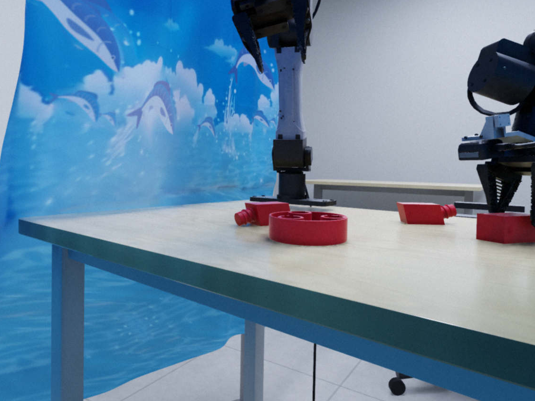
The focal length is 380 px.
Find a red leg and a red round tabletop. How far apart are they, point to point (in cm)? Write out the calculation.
Red leg: pixel (511, 224), depth ≈ 48.3 cm
Red round tabletop: pixel (293, 233), depth ≈ 45.0 cm
Difference in the image plane ≈ 28.0 cm
Depth difference = 48.3 - 45.0 = 3.3 cm
Straight-line distance = sqrt(difference in the image plane^2 + depth difference^2) = sqrt(28.0^2 + 3.3^2) = 28.2 cm
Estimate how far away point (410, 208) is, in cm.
64.3
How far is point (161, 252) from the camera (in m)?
0.397
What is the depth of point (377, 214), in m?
0.770
